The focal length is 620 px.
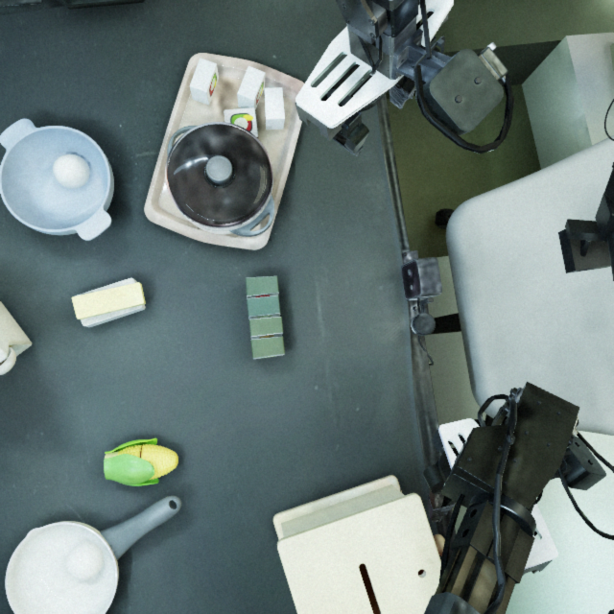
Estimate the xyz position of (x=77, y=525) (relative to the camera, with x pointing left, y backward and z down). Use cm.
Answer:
(24.7, -66.9, 23.4)

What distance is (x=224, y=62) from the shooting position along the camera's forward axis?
2.475ft

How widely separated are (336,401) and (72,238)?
0.36 metres

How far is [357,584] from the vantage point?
1.994ft

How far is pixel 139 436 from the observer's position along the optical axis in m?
0.71

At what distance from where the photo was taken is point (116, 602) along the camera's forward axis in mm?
694

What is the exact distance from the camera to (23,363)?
0.71 metres

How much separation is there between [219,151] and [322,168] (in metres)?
0.14

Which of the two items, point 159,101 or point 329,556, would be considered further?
point 159,101

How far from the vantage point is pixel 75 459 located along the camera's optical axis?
2.318 ft

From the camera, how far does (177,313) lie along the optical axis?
73.2 centimetres

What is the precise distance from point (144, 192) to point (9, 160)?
0.486ft

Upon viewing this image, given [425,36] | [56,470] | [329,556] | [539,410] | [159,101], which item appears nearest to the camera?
[425,36]

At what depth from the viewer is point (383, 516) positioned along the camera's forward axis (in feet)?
2.02

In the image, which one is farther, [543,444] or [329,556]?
[329,556]

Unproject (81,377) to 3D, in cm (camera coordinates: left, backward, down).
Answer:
(25.9, -71.6, 8.1)

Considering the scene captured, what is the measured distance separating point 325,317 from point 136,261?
0.763ft
